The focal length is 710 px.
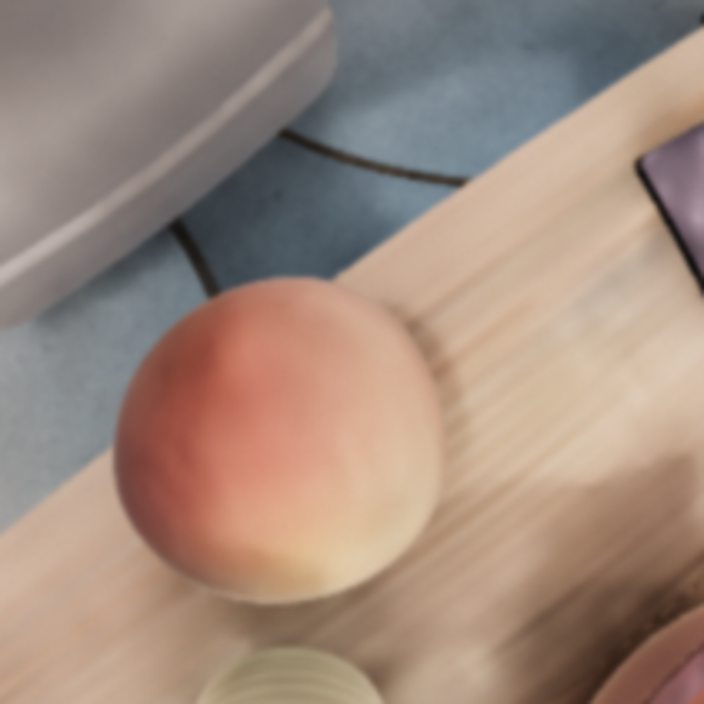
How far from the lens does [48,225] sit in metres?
0.446

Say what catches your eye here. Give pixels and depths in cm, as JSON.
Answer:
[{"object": "orange round fruit", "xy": [241, 432], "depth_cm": 12.5}]

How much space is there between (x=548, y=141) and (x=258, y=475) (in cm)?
14.0

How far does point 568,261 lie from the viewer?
0.204 meters

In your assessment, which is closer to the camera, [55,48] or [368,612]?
[368,612]

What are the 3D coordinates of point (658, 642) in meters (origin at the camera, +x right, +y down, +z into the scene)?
(0.090, 0.081, 0.179)

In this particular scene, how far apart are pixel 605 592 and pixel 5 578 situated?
18.7 cm

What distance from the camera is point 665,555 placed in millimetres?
205

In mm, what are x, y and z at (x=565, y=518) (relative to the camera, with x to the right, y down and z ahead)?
(65, 49, 202)

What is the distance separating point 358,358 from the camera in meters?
0.133

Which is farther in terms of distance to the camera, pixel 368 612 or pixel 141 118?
pixel 141 118

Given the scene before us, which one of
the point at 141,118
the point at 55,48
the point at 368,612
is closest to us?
the point at 368,612

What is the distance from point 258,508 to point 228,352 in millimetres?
30

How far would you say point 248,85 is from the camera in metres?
0.483

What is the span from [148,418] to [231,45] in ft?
1.184

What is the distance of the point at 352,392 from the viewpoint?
13.0 centimetres

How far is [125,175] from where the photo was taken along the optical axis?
0.458 m

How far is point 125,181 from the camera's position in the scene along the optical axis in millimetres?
467
